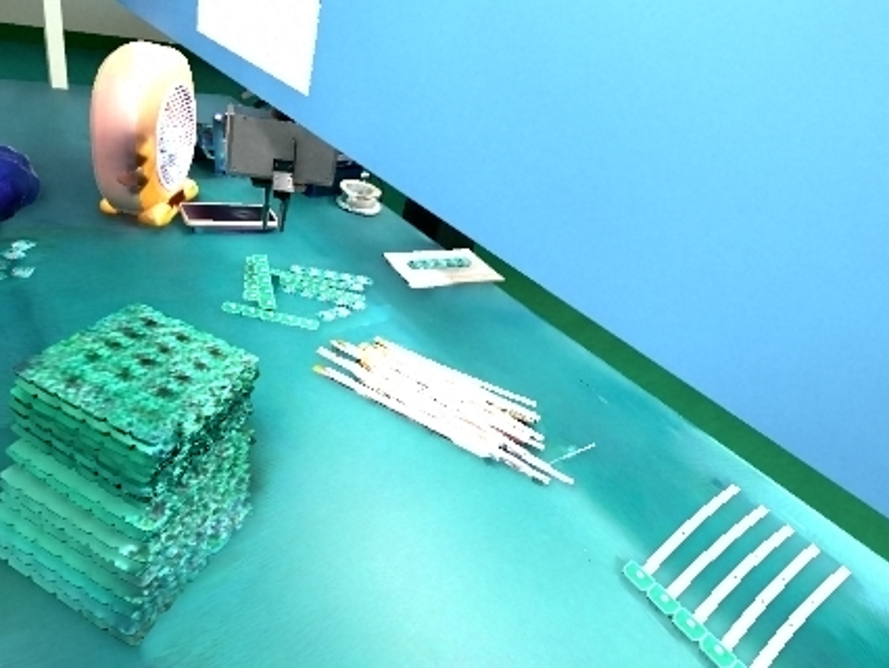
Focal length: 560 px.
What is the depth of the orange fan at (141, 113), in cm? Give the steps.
Actual size: about 29.2 cm
Opposite edges: (140, 42), (145, 225)
Size in the image = sqrt((145 - 140)^2 + (225 - 42)^2) = 183 px
Depth = focal length * actual size / size in the image = 560 * 29.2 / 183 = 89.4 cm
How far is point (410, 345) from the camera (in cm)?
85.7
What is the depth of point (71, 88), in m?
1.59
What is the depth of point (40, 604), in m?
0.44
